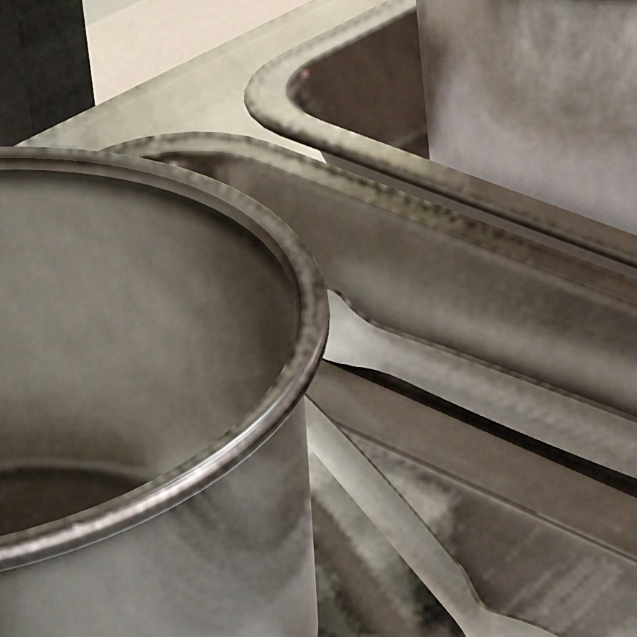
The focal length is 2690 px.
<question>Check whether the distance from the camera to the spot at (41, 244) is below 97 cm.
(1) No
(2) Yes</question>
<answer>2</answer>
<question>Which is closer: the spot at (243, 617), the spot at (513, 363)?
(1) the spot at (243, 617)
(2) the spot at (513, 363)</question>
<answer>1</answer>
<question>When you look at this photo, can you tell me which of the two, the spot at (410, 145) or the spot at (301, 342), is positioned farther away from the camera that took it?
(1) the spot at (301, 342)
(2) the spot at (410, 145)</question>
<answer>2</answer>
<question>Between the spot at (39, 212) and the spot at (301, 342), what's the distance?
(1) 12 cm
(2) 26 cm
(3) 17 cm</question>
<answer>1</answer>
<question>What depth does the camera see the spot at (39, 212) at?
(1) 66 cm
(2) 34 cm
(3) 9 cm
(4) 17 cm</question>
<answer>1</answer>
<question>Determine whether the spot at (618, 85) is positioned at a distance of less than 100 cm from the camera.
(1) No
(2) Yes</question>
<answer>2</answer>
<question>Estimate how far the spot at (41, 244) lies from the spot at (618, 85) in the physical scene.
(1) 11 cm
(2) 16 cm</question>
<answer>2</answer>
